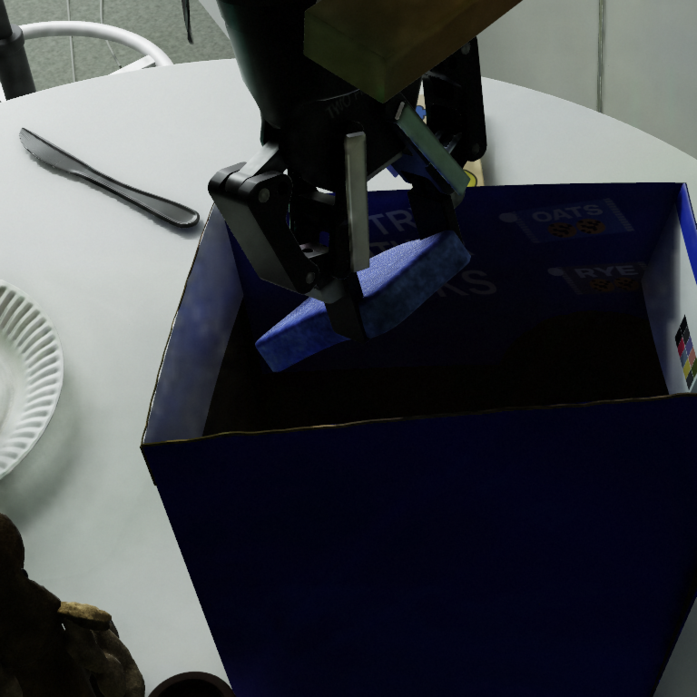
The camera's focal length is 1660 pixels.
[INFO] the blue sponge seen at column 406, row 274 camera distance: 0.727 m
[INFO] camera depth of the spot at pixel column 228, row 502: 0.763 m
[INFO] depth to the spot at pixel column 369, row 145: 0.698 m
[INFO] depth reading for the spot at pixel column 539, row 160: 1.184 m
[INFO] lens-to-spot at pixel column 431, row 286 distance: 0.734 m
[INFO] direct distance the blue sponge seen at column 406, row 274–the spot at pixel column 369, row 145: 0.063 m
